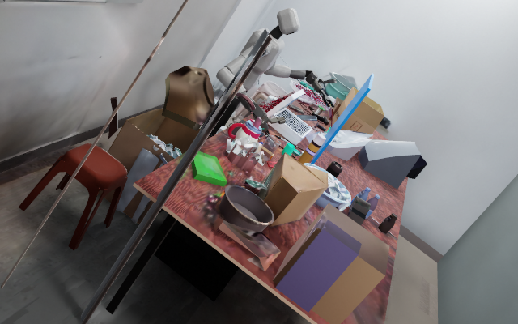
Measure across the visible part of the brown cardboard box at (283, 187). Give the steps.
Actual span ≈ 29.0 cm
Edges: (267, 174), (309, 208)
Span in the image = √((309 − 267)² + (208 − 174)²) = 54 px
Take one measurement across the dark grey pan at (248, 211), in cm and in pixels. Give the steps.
Actual span ≈ 25.5 cm
Edges: (221, 199), (274, 219)
Span in the image = √((274 − 221)² + (219 − 199)²) = 57 px
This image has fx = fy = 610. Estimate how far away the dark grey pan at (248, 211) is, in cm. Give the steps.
Depth = focal length × actual span / span in the image = 610 × 25.5 / 57 = 272.9 cm
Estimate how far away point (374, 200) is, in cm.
363.6
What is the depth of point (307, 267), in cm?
237.6
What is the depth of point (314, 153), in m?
3.72
